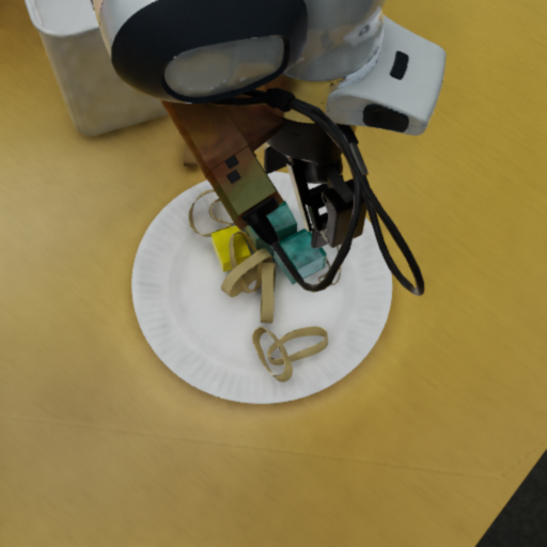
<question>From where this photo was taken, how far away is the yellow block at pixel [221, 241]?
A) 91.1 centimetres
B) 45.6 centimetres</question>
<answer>A)</answer>
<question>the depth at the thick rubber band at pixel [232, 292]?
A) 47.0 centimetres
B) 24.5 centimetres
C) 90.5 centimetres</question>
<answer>C)</answer>
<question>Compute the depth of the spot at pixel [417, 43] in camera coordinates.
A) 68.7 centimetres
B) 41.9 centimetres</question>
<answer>A)</answer>
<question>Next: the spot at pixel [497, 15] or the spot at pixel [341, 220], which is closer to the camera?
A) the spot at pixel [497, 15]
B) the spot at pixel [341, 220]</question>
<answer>B)</answer>
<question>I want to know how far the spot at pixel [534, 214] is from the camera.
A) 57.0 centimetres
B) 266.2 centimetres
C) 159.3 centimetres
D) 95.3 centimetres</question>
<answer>D)</answer>
